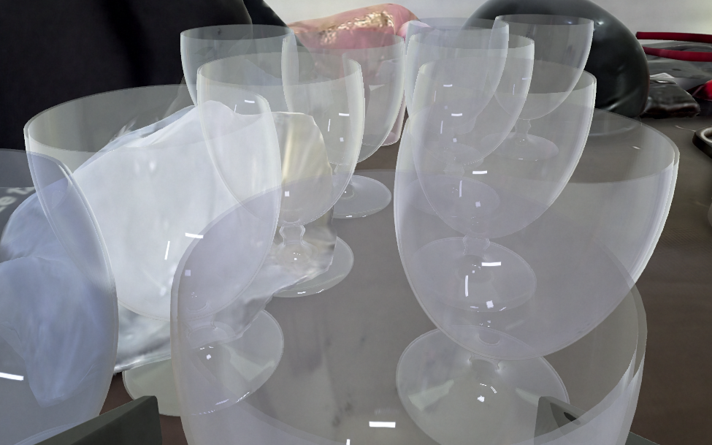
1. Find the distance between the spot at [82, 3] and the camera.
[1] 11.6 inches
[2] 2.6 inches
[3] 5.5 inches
1
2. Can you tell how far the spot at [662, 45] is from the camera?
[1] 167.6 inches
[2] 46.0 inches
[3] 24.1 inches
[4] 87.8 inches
3
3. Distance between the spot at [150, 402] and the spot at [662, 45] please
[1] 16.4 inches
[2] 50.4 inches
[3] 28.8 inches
3
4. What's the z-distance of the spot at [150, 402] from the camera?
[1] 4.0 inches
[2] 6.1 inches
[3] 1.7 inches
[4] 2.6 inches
1
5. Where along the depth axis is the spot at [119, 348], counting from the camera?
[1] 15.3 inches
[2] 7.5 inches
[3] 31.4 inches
2
